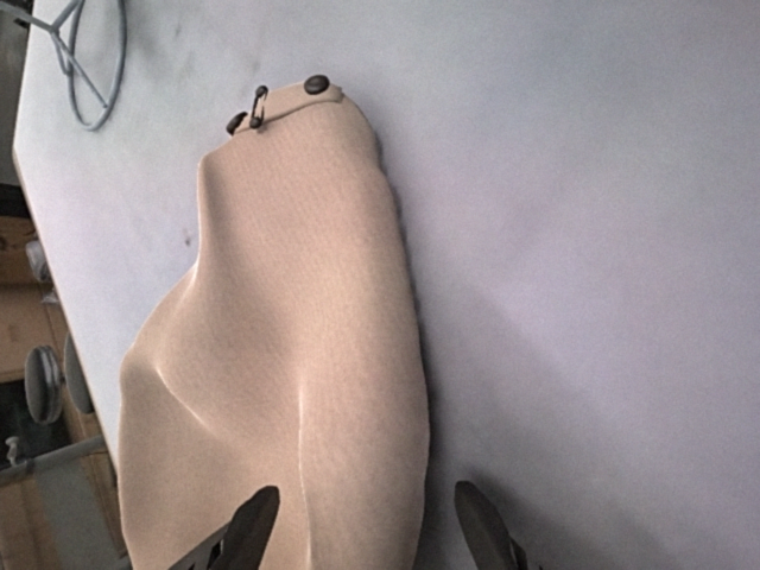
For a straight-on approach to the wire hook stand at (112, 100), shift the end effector 229 mm left and 183 mm up.
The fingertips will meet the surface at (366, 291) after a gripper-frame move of 1 mm left, 65 mm up and 23 mm forward.
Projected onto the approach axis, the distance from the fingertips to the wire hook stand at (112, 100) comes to 221 mm.
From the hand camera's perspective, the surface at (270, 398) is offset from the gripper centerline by 3 mm up.
